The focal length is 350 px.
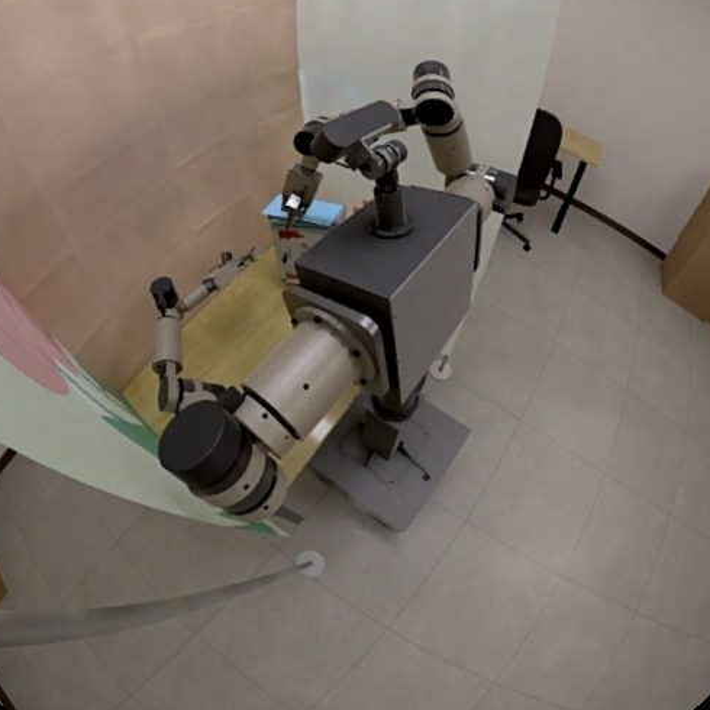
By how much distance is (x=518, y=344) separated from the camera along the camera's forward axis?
1931mm

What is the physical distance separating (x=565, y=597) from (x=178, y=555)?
71.90 inches

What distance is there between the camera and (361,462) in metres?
1.301

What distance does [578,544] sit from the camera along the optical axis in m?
1.330

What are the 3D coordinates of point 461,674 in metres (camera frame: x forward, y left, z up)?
(1.054, -0.465, -1.413)

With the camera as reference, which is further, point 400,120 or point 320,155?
point 400,120

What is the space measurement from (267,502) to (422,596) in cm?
125.4

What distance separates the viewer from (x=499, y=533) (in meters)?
1.399

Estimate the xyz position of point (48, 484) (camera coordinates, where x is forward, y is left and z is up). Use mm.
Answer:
(1413, 1772, -799)

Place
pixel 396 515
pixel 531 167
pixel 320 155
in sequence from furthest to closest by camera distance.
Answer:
pixel 531 167, pixel 396 515, pixel 320 155

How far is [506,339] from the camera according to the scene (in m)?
1.947

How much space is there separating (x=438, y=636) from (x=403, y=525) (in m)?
0.631

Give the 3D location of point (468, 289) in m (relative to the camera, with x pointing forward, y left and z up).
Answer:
(0.688, -0.234, 0.133)

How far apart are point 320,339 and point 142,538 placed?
5.281 ft

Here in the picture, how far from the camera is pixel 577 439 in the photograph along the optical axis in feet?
5.300

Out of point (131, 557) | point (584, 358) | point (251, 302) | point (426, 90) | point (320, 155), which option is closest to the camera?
point (320, 155)

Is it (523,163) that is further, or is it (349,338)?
(523,163)

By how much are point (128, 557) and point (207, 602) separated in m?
1.508

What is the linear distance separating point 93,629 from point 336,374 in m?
0.400

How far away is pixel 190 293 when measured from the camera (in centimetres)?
82.1

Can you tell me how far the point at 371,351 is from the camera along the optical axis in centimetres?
47.1

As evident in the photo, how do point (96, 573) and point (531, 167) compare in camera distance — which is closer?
point (96, 573)

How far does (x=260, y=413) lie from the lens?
42.4 centimetres
